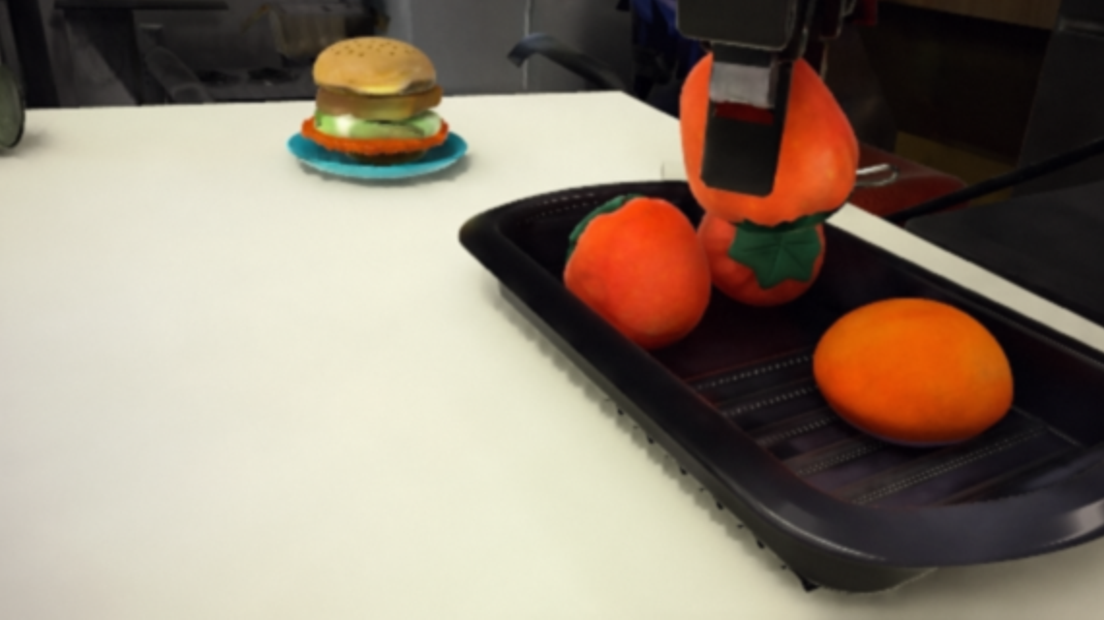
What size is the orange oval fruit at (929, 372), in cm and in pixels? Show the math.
Physical size ≈ 5.8 cm
Edge pixels: (813, 372), (1010, 372)
Apparent size = 1010 - 813 = 197 px
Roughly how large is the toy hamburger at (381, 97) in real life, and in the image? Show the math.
Physical size ≈ 6.7 cm
Edge pixels: (368, 162), (393, 40)
Apparent size = √((393 - 368)² + (162 - 40)²) = 125 px
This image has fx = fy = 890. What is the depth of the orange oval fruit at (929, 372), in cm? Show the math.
Depth = focal length × physical size / apparent size = 890 × 5.8 / 197 = 26.2 cm
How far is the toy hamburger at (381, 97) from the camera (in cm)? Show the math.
Depth = focal length × physical size / apparent size = 890 × 6.7 / 125 = 47.7 cm
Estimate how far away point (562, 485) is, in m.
0.25
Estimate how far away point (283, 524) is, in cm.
22.7
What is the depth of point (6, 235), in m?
0.38
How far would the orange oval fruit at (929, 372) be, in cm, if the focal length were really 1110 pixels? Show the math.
Depth = focal length × physical size / apparent size = 1110 × 5.8 / 197 = 32.7 cm
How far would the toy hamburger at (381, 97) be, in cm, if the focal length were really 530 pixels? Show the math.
Depth = focal length × physical size / apparent size = 530 × 6.7 / 125 = 28.4 cm
